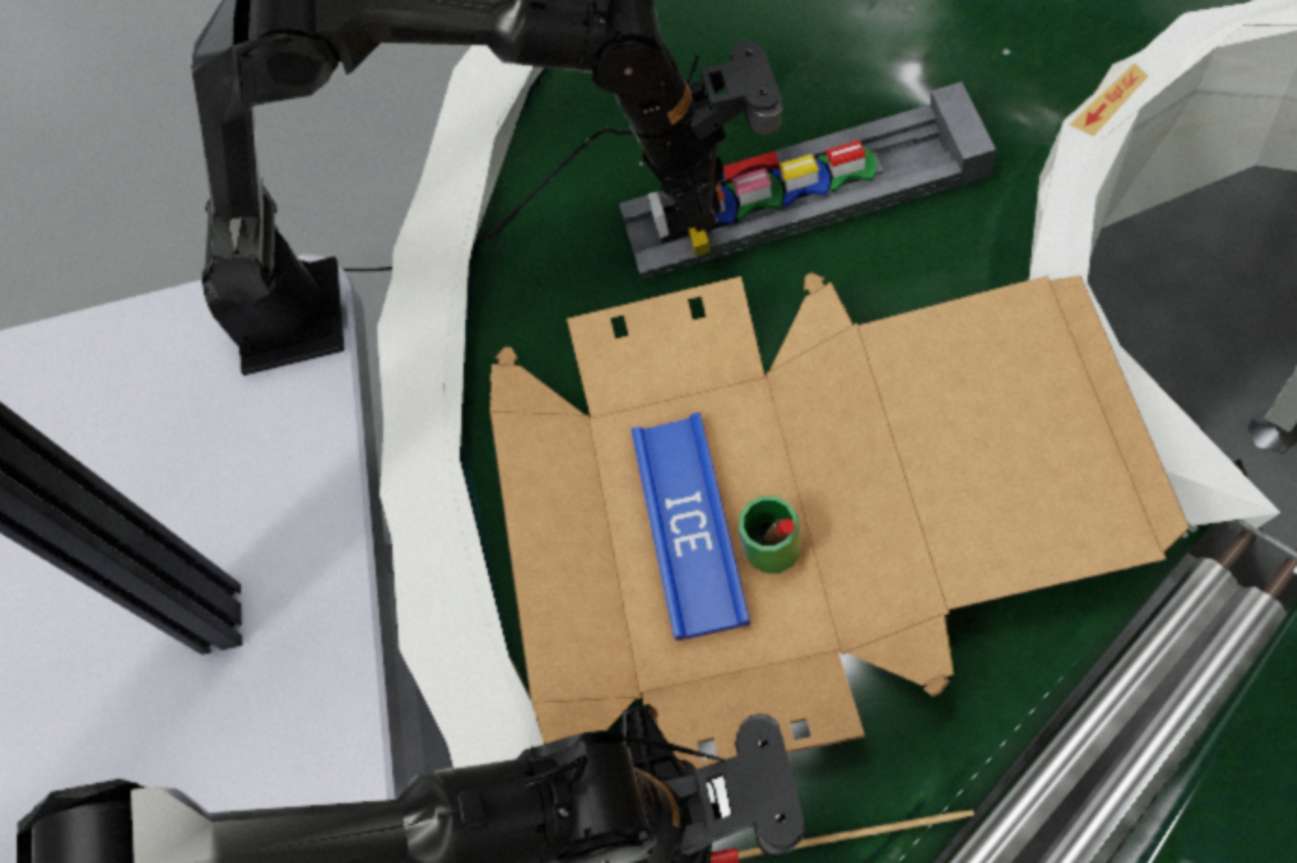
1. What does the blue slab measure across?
Best guess: 61 millimetres.
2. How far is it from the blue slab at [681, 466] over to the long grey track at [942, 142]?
Close to 404 millimetres.
